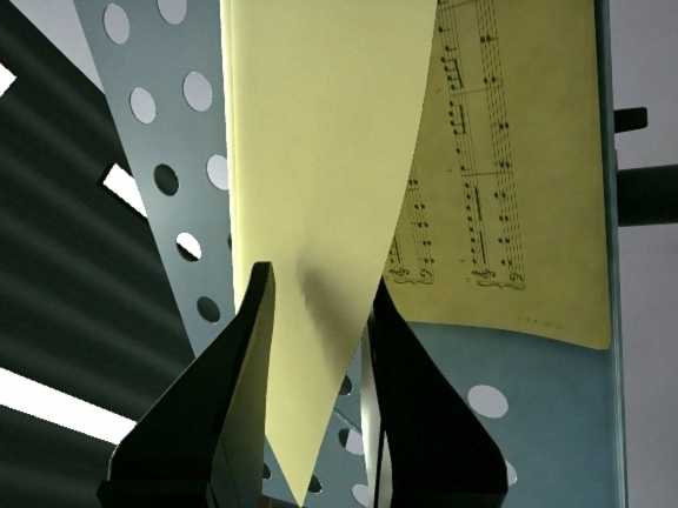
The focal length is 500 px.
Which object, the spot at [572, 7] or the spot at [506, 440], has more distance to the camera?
spot at [506, 440]

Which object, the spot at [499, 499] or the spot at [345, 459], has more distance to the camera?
spot at [345, 459]

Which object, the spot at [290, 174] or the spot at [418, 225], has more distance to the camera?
spot at [418, 225]

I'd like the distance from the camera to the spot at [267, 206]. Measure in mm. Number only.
174

